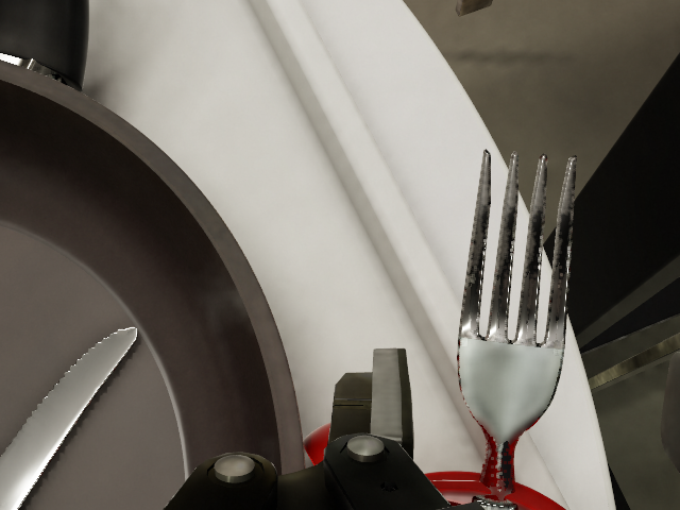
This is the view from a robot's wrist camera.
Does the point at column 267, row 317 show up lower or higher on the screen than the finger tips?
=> Higher
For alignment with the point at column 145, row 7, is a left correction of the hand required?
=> Yes
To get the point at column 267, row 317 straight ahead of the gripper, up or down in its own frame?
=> Down
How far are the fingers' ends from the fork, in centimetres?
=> 2.5cm
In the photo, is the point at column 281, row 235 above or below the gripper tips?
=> Above
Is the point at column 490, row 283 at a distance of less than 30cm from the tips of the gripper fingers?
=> Yes
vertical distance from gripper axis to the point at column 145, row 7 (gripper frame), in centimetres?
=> Up: 7.4cm
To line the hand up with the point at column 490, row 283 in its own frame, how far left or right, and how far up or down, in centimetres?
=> Right: 1.4cm / down: 2.8cm
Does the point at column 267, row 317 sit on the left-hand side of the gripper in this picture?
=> Yes
